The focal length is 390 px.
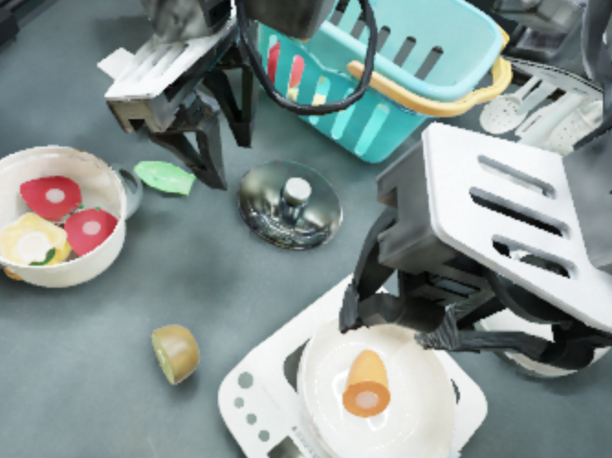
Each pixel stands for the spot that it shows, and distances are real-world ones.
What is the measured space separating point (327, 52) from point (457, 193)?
303 mm

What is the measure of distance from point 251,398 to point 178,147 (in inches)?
7.82

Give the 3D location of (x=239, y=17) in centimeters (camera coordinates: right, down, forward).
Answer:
(-3.7, -10.8, 20.8)

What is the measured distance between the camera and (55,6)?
47.6cm

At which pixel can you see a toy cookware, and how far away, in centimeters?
(290,217), 39.5 centimeters

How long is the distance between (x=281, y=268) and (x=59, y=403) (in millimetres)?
222

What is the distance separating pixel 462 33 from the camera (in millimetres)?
483

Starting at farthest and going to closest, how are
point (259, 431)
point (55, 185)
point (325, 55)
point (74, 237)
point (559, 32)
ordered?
point (325, 55)
point (55, 185)
point (74, 237)
point (259, 431)
point (559, 32)

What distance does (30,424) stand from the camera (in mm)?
241

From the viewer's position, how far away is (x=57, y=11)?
1.551 feet

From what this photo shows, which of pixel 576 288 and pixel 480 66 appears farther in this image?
pixel 480 66

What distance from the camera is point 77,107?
40.6 cm

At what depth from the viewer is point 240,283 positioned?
1.171 feet

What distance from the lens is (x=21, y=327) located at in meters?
0.272

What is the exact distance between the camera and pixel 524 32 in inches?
7.60

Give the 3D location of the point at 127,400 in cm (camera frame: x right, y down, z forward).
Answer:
(-14.1, 13.4, 27.2)

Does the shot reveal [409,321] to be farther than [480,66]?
No

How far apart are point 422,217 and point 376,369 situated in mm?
196

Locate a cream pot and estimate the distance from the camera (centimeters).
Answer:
(96,176), 32.8 centimeters
